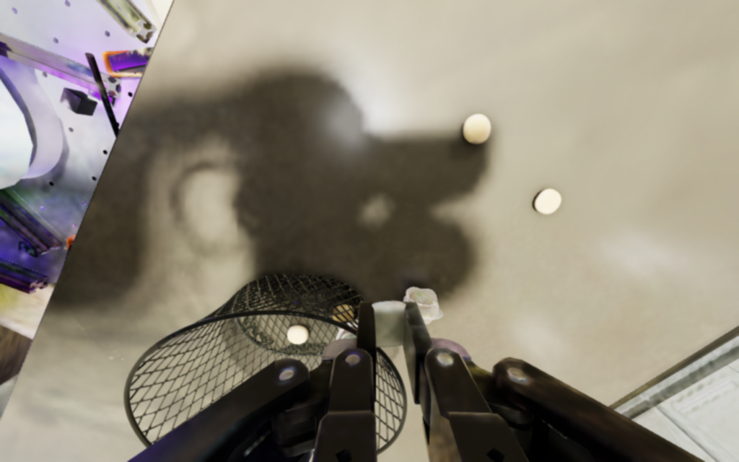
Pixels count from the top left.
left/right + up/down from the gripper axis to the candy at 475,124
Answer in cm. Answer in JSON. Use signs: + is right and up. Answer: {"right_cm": 7.8, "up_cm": 11.9}
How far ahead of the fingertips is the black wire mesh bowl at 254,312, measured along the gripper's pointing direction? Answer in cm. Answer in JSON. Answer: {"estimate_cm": 2.2}
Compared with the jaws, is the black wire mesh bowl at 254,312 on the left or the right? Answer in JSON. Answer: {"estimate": "left"}
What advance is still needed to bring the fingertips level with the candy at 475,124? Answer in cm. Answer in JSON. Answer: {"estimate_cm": 9.8}
